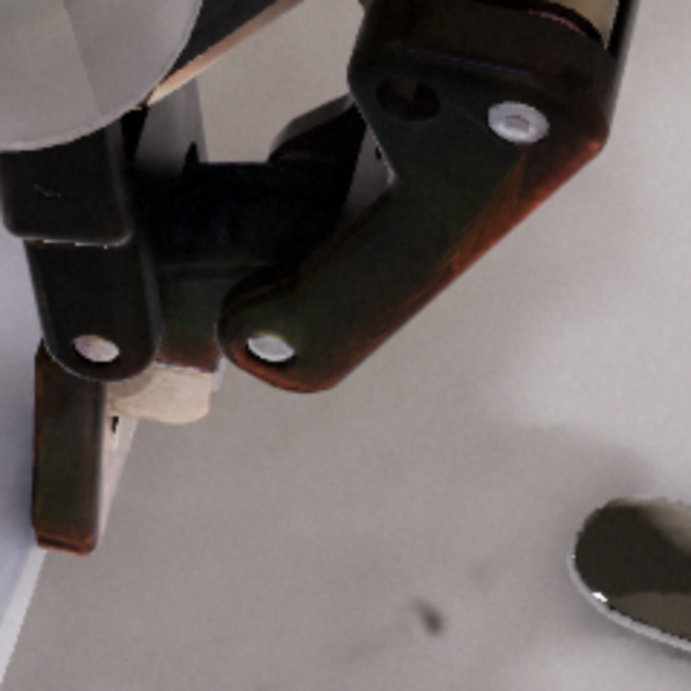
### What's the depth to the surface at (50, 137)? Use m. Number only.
0.218

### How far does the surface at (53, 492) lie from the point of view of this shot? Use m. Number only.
0.409

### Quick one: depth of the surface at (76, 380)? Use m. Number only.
0.392

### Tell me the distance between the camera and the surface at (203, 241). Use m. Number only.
0.381

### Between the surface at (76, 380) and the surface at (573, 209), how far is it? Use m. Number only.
0.139

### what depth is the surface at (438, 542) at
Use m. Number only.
0.482

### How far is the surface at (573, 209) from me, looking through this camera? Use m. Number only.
0.516

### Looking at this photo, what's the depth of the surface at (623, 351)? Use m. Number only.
0.502

